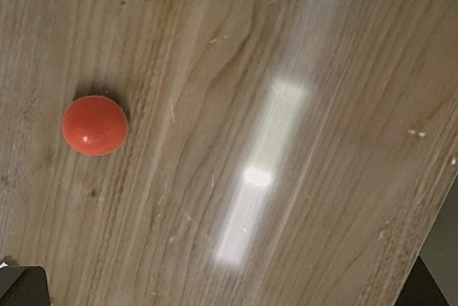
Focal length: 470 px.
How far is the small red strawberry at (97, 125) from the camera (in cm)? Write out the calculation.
Physical size ≈ 4.2 cm
Endpoints: (62, 125), (127, 125)
Size in pixels = 127 − 62 = 65 px
Distance from the camera = focal length × physical size ÷ size in pixels = 470 × 4.2 ÷ 65 = 30.4 cm
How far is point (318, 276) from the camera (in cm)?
36.9
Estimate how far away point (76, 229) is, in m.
0.36
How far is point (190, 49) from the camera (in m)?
0.32
